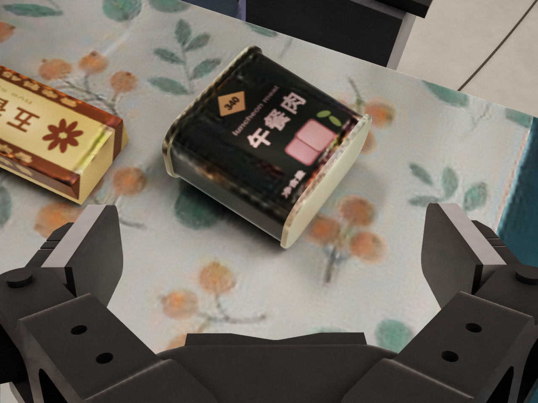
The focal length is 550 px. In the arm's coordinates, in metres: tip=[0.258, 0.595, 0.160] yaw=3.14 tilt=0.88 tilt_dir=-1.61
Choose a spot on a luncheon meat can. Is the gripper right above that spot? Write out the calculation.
Luncheon meat can: at (280, 156)
Where the gripper would land: (256, 351)
Error right in the image ≈ 0.013 m
Error up in the image ≈ 0.097 m
Image right, in the arm's axes = (cos(yaw), sin(yaw)) = (cos(3.14), sin(3.14)) = (-1.000, 0.002)
Image up, in the arm's axes = (-sin(yaw), cos(yaw)) = (-0.002, -1.000)
Move = error right · image right + error up · image up = 0.013 · (-1.000, 0.002) + 0.097 · (-0.002, -1.000) = (-0.013, -0.097) m
Goal = tip + move = (0.258, 0.595) + (-0.013, -0.097) = (0.245, 0.498) m
Length of the move = √((-0.013)² + (-0.097)²) = 0.098 m
Lined up (within 0.02 m)? 0.098 ≥ 0.02, so no
